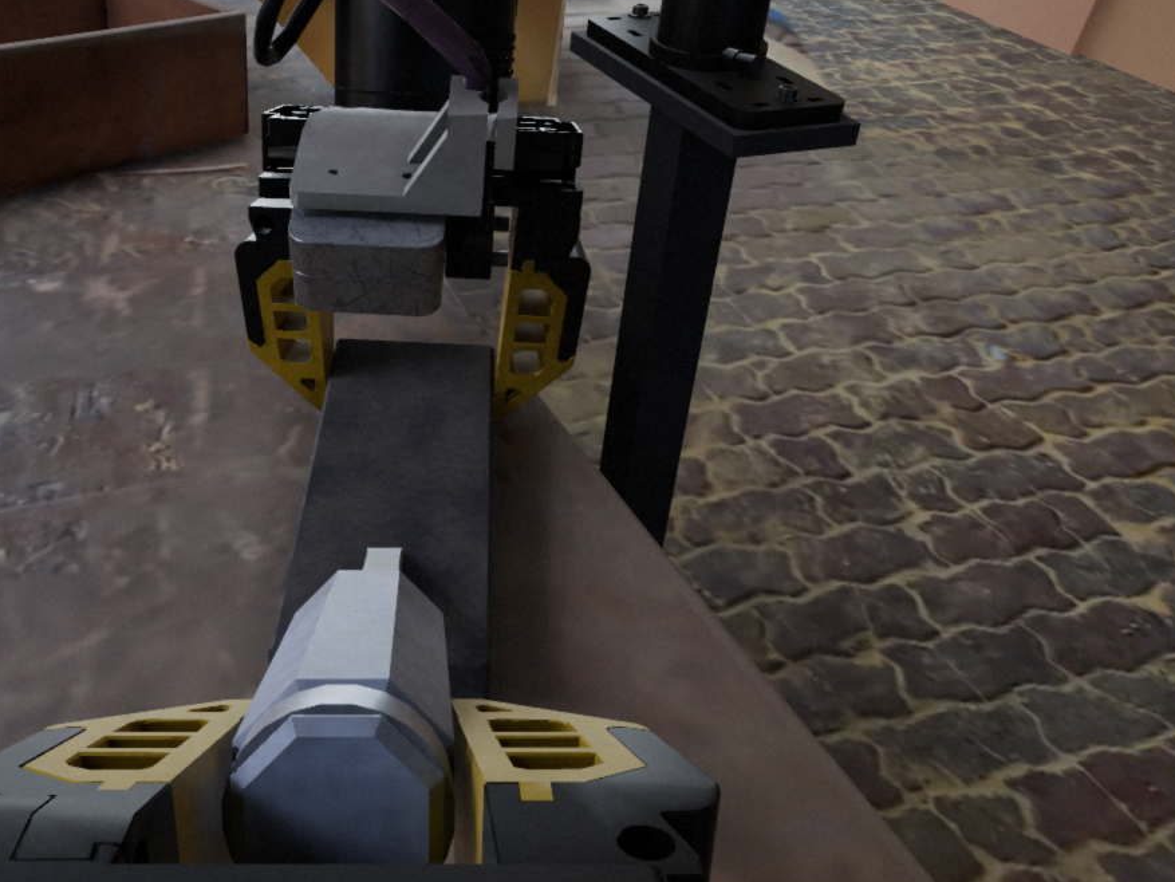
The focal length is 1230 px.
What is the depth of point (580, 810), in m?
0.13
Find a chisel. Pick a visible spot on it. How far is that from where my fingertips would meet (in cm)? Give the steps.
Where the fingertips would meet: at (358, 733), depth ~ 19.7 cm
Chisel: at (302, 772), depth ~ 14.6 cm
Ahead = object depth - fingertip depth = 14.6 - 19.7 = -5.1 cm
Right of the fingertips ~ -0.4 cm
Down from the fingertips ~ 0.0 cm
Total distance = sqrt(ahead**2 + right**2 + down**2) = sqrt((-5.1)**2 + (-0.4)**2 + 0.0**2) = 5.1 cm
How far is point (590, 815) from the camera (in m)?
0.13
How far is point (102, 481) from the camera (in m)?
0.41
